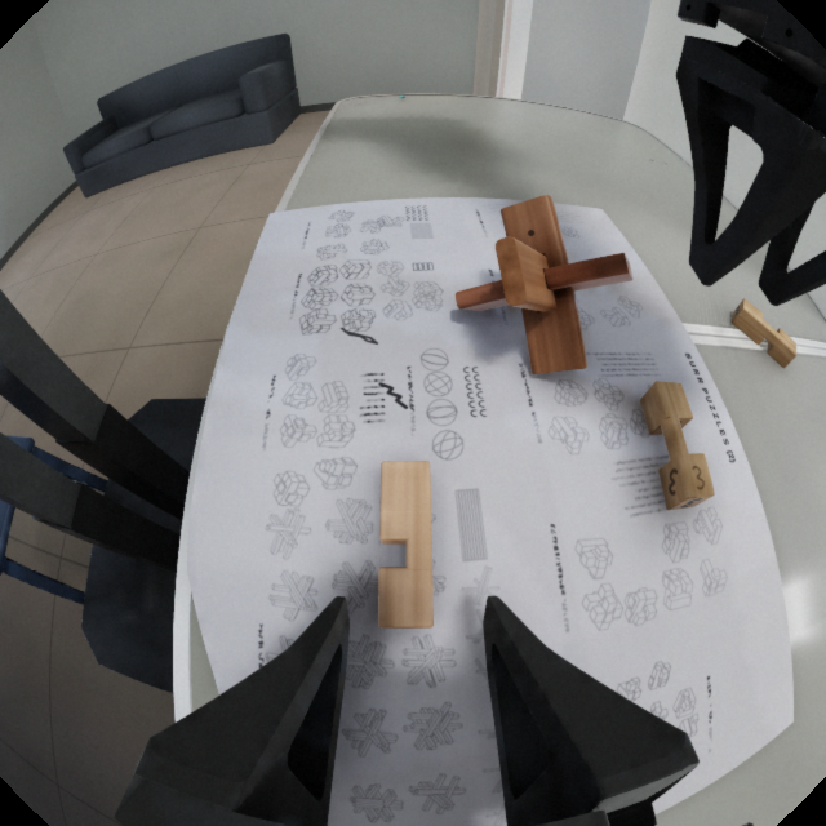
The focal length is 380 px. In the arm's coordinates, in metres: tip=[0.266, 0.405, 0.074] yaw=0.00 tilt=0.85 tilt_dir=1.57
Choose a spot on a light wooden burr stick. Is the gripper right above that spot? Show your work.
Light wooden burr stick: pixel (400, 511)
Spot straight below the gripper: (416, 611)
Offset right in the picture: about -0.005 m
Offset up in the picture: about 0.036 m
Picture right, in the arm's axes = (cos(yaw), sin(yaw)) = (cos(0.00), sin(0.00)) = (1.000, 0.000)
Picture up, in the arm's axes = (-sin(yaw), cos(yaw)) = (0.000, 1.000)
Move = offset right * picture right + offset up * picture up = -0.005 * (1.000, 0.000) + 0.036 * (0.000, 1.000) = (-0.005, 0.036) m
New position = tip + move = (0.266, 0.405) + (-0.005, 0.036) = (0.261, 0.441) m
Distance to move = sqrt((-0.005)^2 + 0.036^2) = 0.036 m
Lined up (within 0.02 m)? 0.036 >= 0.02, so no
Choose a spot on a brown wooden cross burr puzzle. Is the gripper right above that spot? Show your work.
Brown wooden cross burr puzzle: pixel (605, 274)
Spot straight below the gripper: (416, 611)
Offset right in the picture: about 0.082 m
Offset up in the picture: about 0.123 m
Picture right, in the arm's axes = (cos(yaw), sin(yaw)) = (cos(0.00), sin(0.00)) = (1.000, 0.000)
Picture up, in the arm's axes = (-sin(yaw), cos(yaw)) = (0.000, 1.000)
Move = offset right * picture right + offset up * picture up = 0.082 * (1.000, 0.000) + 0.123 * (0.000, 1.000) = (0.082, 0.123) m
New position = tip + move = (0.266, 0.405) + (0.082, 0.123) = (0.348, 0.528) m
Distance to move = sqrt(0.082^2 + 0.123^2) = 0.148 m
Lined up (within 0.02 m)? 0.148 >= 0.02, so no
